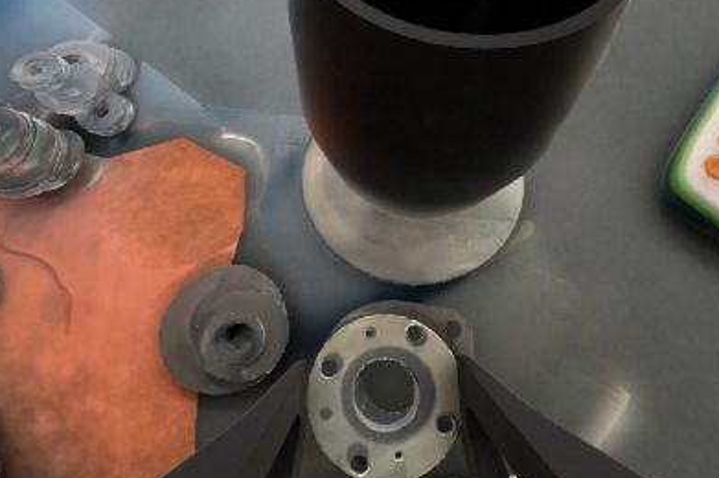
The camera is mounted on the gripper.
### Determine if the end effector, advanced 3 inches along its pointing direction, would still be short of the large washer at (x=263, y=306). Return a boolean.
False

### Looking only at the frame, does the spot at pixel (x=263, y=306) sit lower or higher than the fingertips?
Higher

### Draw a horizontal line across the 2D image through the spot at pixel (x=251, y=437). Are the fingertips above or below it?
Above

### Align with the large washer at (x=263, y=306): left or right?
left

